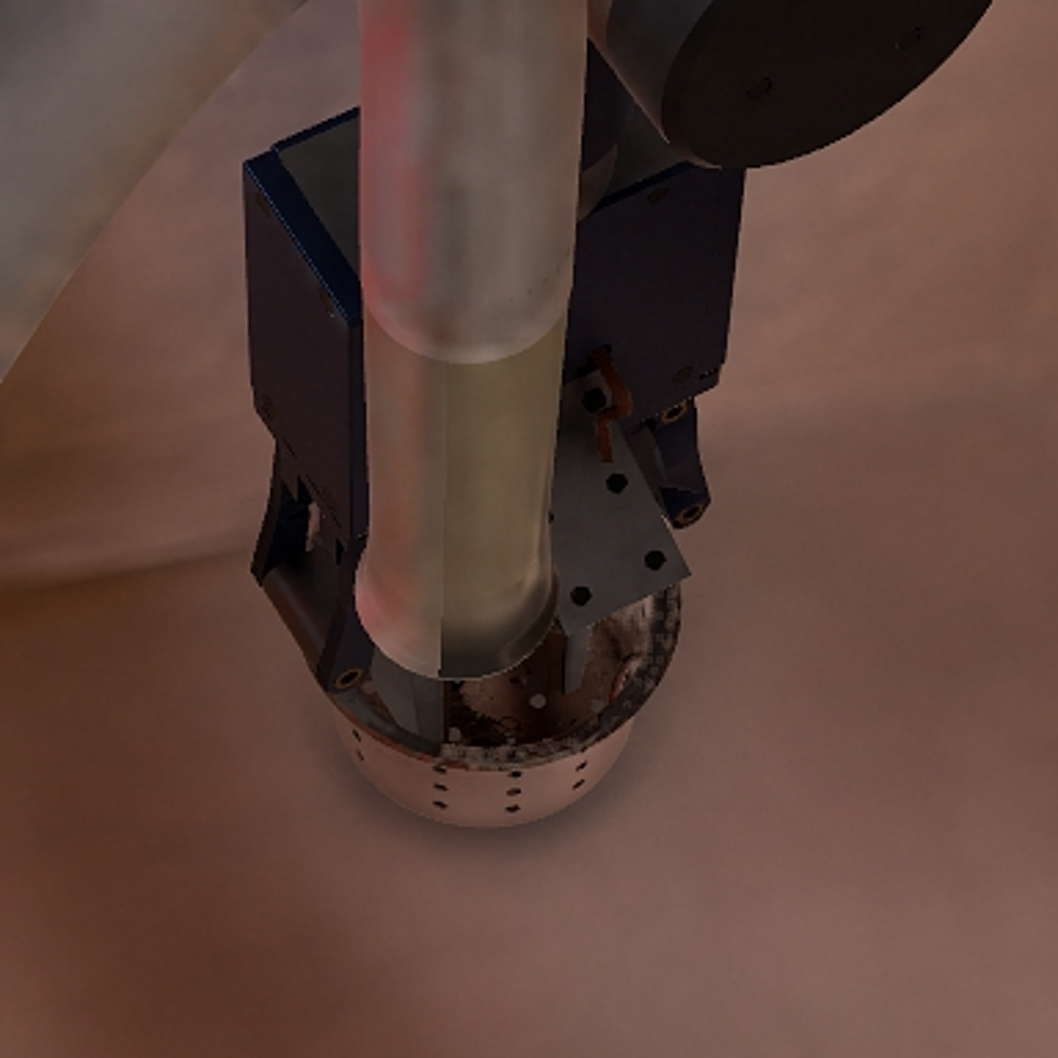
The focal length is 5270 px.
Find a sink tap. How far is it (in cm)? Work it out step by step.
Position in the image: (450, 588)
Endpoints: (364, 339), (564, 340)
Span in the image = √((564 − 364)² + (340 − 339)²) = 200 px
Actual span ≈ 1.9 cm
Depth = focal length × actual span / span in the image = 5270 × 1.9 / 200 = 50.1 cm
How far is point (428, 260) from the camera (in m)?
0.474
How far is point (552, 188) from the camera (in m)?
0.469
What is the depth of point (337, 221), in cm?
92.3
